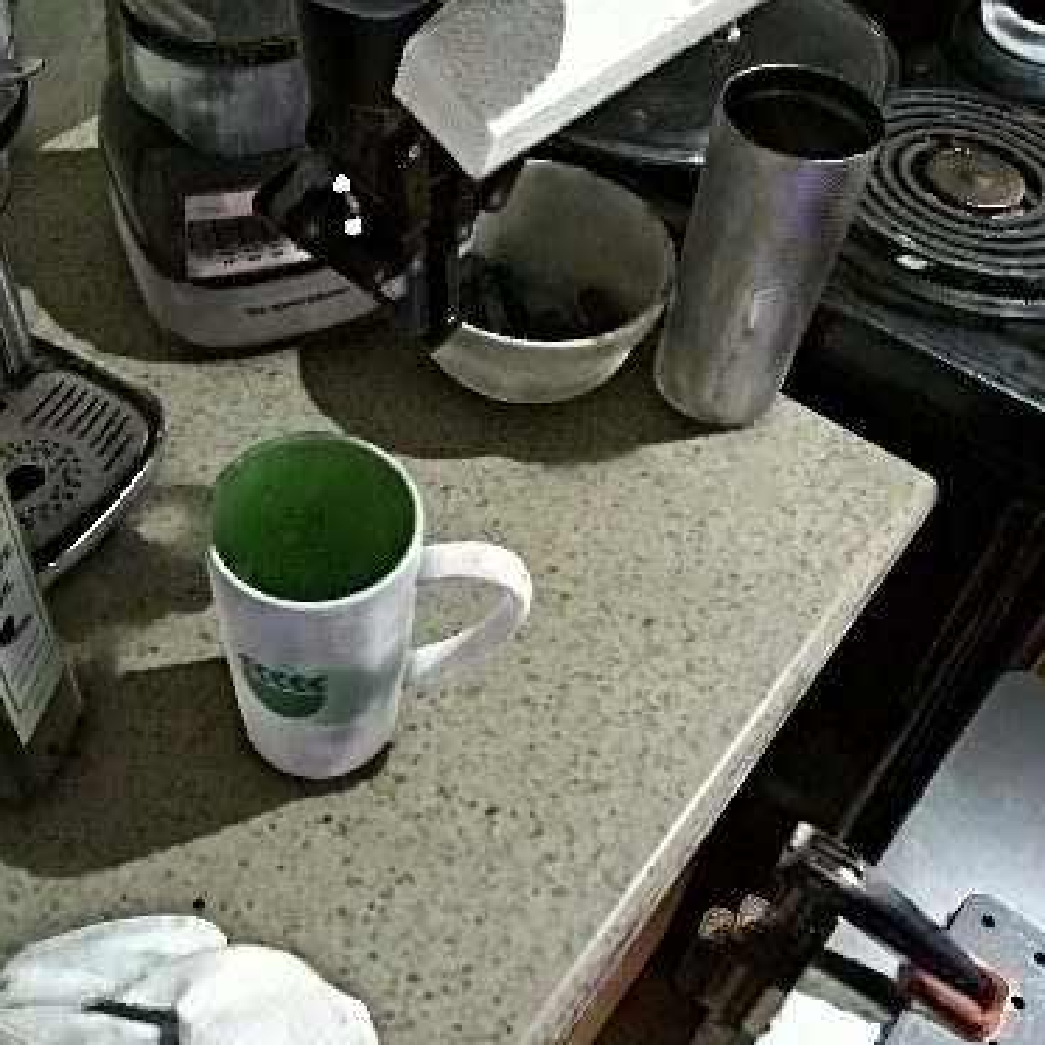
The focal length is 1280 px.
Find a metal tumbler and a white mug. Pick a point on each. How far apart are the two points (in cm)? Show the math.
Metal tumbler: pixel (727, 303), depth: about 65.9 cm
White mug: pixel (312, 699), depth: about 50.7 cm
Difference in the image plane: about 26.0 cm
Depth difference = 65.9 - 50.7 = 15.2 cm
Straight-line distance = sqrt(difference in the image plane^2 + depth difference^2) = sqrt(26.0^2 + 15.2^2) = 30.1 cm
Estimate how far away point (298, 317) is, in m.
0.739
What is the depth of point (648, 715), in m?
0.603
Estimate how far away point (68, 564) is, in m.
0.636
